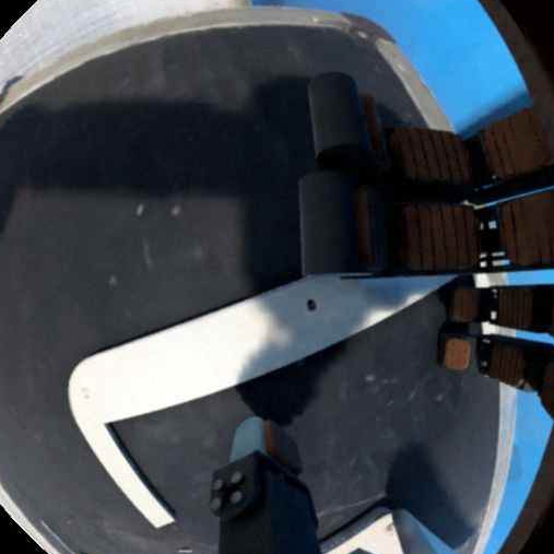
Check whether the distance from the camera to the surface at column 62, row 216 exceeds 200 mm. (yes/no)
No.
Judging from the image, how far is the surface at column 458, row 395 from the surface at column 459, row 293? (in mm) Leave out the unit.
77
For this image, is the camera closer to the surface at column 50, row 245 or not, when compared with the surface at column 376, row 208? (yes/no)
No.
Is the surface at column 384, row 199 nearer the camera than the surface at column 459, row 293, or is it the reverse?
surface at column 384, row 199
